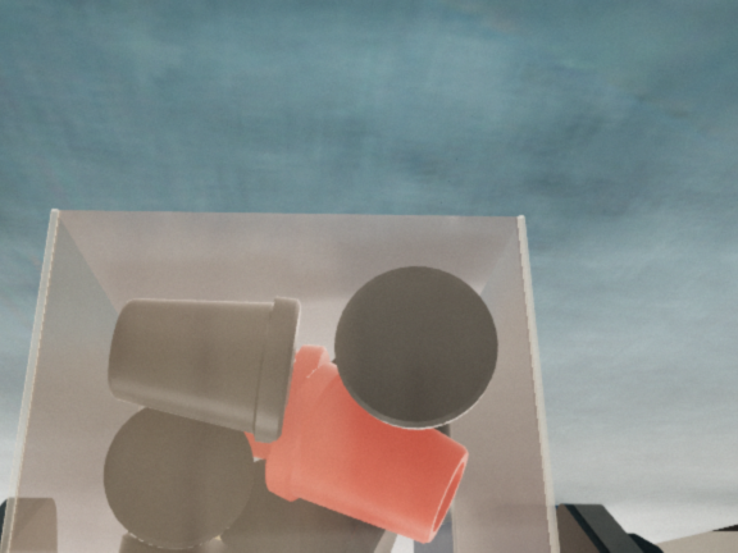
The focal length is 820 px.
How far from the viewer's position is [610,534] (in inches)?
5.01

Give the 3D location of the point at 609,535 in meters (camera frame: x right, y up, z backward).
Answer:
(0.037, -0.040, -0.127)

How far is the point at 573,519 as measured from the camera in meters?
0.133

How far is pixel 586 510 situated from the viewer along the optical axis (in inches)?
5.37

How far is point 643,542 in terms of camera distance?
0.441ft

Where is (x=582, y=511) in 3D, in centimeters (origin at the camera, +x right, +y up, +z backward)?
(3.5, -3.9, -13.6)

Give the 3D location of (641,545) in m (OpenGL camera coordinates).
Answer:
(0.044, -0.044, -0.133)

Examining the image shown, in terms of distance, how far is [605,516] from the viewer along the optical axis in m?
0.134

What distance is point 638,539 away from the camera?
135mm

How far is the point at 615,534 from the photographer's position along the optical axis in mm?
127

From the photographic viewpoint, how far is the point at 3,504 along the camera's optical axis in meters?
0.130

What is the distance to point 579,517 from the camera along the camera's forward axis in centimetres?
13.3
